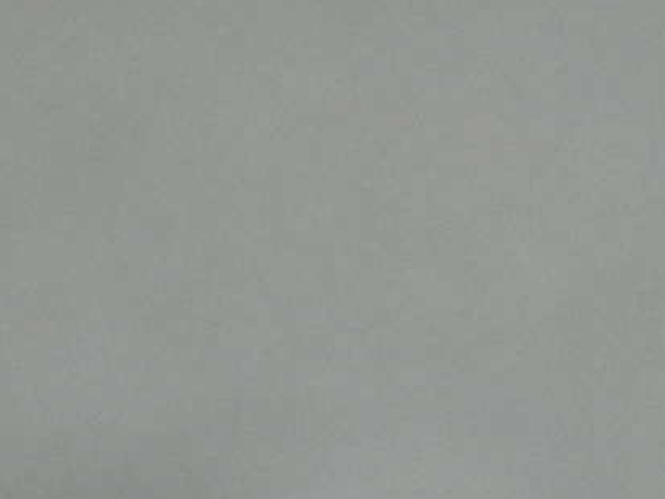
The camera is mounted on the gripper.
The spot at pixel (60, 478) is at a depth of 280 millimeters.
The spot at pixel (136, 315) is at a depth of 278 millimeters.
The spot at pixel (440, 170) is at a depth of 294 millimeters.
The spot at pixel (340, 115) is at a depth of 284 millimeters.
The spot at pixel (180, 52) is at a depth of 271 millimeters.
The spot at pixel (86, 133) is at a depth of 268 millimeters.
